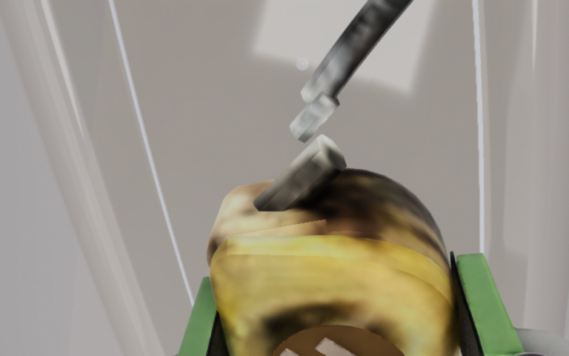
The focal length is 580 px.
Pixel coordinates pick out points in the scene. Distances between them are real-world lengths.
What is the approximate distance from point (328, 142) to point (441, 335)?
0.05 metres

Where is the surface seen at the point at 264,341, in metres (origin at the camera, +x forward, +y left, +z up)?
(0.142, 0.005, -0.040)

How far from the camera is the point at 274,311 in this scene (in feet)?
0.45

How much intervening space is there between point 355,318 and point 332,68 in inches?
2.34

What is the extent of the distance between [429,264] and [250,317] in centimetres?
4.4

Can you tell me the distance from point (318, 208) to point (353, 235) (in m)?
0.01

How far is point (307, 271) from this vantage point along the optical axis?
129 millimetres

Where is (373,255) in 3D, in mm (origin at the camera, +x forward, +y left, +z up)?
(129, -20, -17)

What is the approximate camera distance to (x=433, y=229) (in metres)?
0.15

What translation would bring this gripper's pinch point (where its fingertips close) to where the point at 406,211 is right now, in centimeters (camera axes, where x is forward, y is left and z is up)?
(-1.6, -1.4, 2.1)

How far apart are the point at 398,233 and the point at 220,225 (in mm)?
44

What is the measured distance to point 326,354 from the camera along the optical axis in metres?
0.13

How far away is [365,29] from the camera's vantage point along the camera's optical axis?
136mm

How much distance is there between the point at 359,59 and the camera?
140 mm

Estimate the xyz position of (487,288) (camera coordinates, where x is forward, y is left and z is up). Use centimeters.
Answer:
(13.4, -4.7, -2.5)

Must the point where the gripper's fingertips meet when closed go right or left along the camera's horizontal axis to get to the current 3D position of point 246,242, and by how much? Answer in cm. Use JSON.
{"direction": "left", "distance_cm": 2.5}

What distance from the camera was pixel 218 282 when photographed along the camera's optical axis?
0.14 metres

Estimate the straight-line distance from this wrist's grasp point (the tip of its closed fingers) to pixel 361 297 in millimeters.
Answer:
31

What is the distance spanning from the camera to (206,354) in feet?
0.42

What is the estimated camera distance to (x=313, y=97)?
14.4cm

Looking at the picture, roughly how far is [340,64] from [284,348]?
6.8 cm

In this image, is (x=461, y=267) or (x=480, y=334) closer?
(x=480, y=334)
